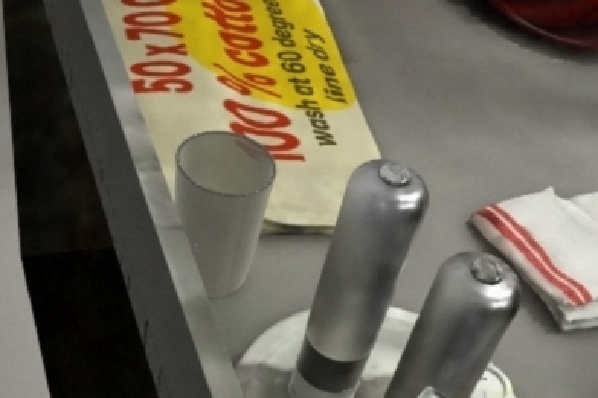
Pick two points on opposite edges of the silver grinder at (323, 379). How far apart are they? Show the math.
Physical span ≈ 4.7 cm
Edges: (294, 369), (356, 390)
Span in the image = sqrt((356 - 294)^2 + (390 - 369)^2) = 65 px
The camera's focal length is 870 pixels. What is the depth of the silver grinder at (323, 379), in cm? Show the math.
Depth = focal length * physical span / span in the image = 870 * 4.7 / 65 = 62.9 cm
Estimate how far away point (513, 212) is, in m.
0.835
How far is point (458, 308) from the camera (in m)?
0.463
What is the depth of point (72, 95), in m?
0.851
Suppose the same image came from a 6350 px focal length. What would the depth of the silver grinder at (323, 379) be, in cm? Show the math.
Depth = focal length * physical span / span in the image = 6350 * 4.7 / 65 = 459.2 cm
